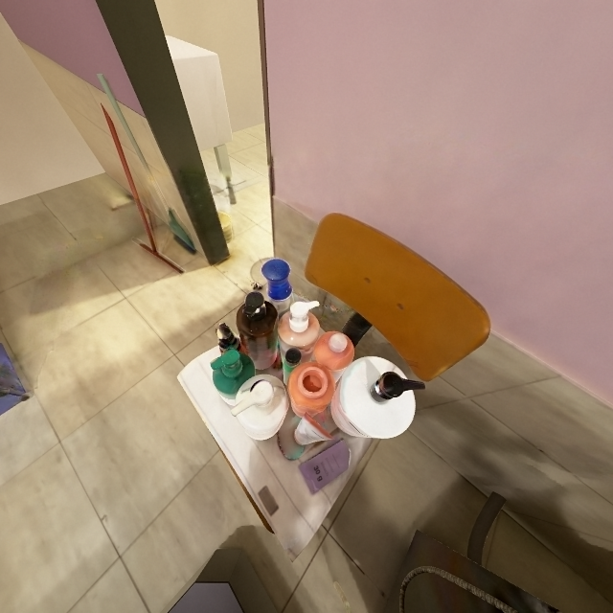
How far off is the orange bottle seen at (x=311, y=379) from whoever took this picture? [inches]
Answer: 14.6 inches
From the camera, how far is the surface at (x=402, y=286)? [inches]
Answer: 16.0 inches
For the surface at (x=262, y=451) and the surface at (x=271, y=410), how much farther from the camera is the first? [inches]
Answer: 5.0 inches
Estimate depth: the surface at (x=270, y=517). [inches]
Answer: 16.1 inches
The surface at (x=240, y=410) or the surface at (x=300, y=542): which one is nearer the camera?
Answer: the surface at (x=240, y=410)
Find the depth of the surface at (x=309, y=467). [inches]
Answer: 17.7 inches
